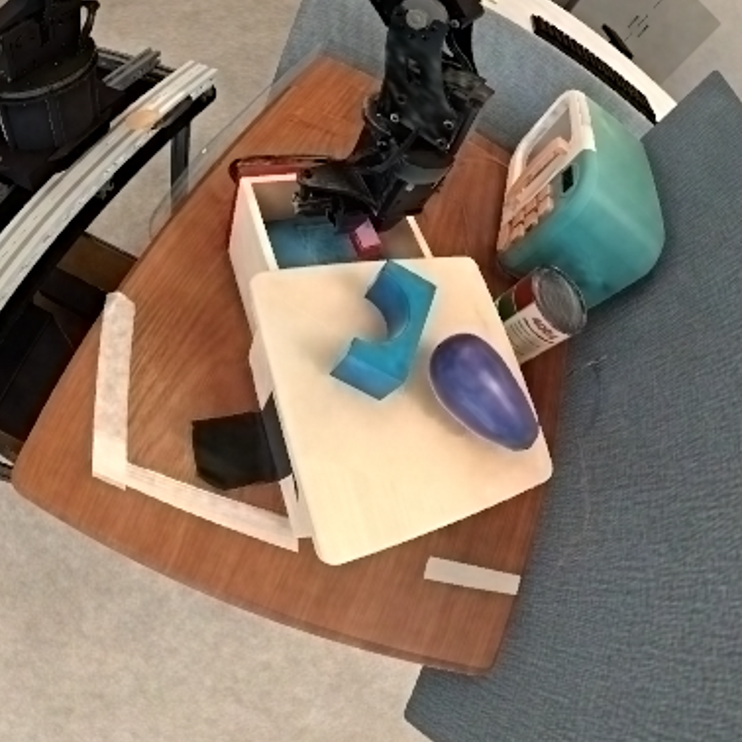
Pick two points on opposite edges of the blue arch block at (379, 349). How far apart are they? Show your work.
True size: about 6.5 cm
Edges: (361, 391), (413, 273)
Apparent size = sqrt((413 - 361)^2 + (391 - 273)^2) = 129 px
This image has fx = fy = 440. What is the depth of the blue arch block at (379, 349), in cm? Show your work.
Depth = focal length * true size / apparent size = 440 * 6.5 / 129 = 22.2 cm
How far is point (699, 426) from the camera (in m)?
0.223
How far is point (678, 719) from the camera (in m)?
0.133
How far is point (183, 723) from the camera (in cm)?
72.0
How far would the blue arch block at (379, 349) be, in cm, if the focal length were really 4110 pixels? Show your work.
Depth = focal length * true size / apparent size = 4110 * 6.5 / 129 = 207.1 cm
